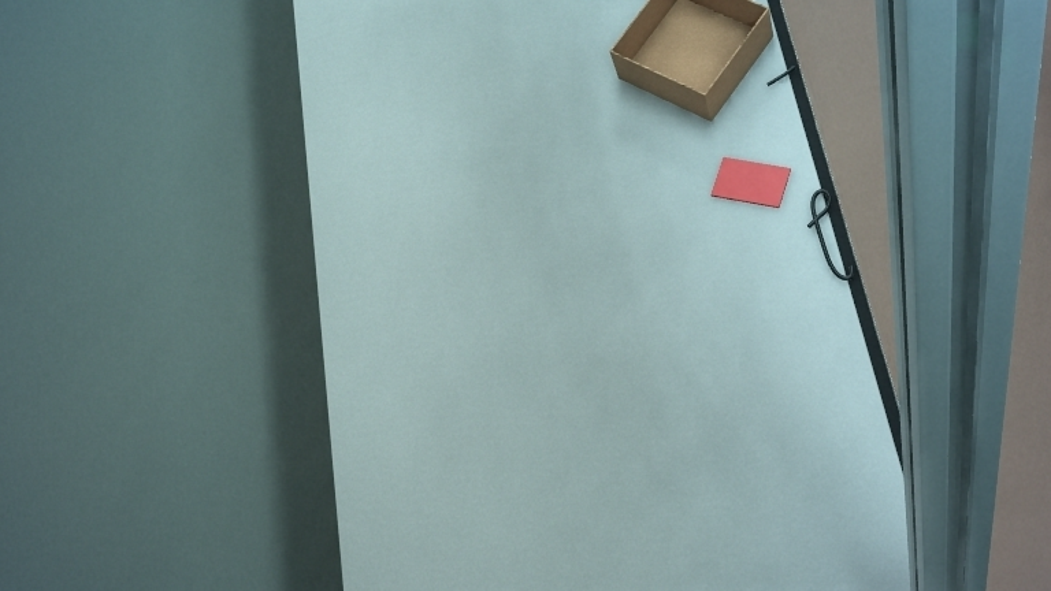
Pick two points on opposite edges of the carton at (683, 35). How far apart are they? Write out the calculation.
Real size: about 18.6 cm
Edge pixels: (643, 6), (742, 78)
Size in the image = sqrt((742 - 643)^2 + (78 - 6)^2) = 122 px
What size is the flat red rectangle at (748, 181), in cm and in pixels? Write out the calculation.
Real size: about 9.9 cm
Edge pixels: (717, 176), (785, 188)
Size in the image = sqrt((785 - 717)^2 + (188 - 176)^2) = 69 px
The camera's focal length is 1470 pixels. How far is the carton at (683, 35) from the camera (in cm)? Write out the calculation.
Distance = focal length * real size / size in the image = 1470 * 18.6 / 122 = 224.1 cm
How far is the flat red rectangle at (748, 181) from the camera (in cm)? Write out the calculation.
Distance = focal length * real size / size in the image = 1470 * 9.9 / 69 = 210.9 cm
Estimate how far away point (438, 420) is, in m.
2.05
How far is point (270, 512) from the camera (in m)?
2.86
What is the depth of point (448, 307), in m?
2.12
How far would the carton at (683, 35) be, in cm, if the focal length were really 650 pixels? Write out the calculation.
Distance = focal length * real size / size in the image = 650 * 18.6 / 122 = 99.1 cm
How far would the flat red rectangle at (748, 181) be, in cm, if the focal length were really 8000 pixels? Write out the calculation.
Distance = focal length * real size / size in the image = 8000 * 9.9 / 69 = 1147.8 cm
